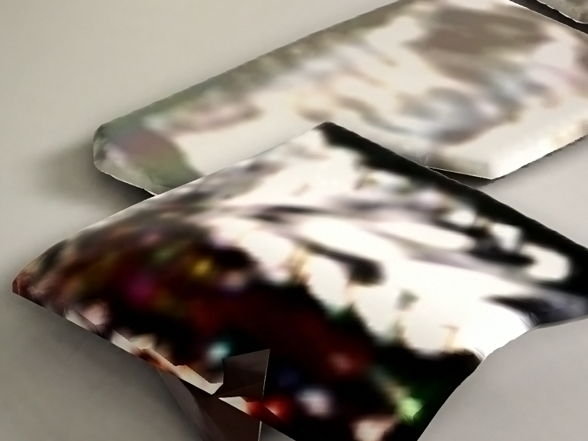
What's the distance from my viewpoint to the spot at pixel x=462, y=28? A rough figure will do.
43 centimeters.
Tell me the distance from the viewpoint to the spot at pixel x=392, y=401. A rough figure will do.
29 centimeters.
Estimate depth: the black white small package at pixel x=361, y=283. A rough figure will do.
31 centimeters.
How far does the spot at pixel x=238, y=134 lie from the point of view of this shot? A rough figure will do.
39 centimeters.
How far from the spot at pixel x=568, y=382 is the black white small package at pixel x=361, y=283? A rough figure will do.
6 centimeters.
Depth reading at the spot at pixel x=216, y=81? A rough figure will do.
41 centimeters.
Along the viewing direction, how far away is the spot at pixel x=59, y=197? A rough figure will do.
38 centimeters.
How far from the camera would you say the spot at pixel x=568, y=382 is? A rough figure will do.
34 centimeters.
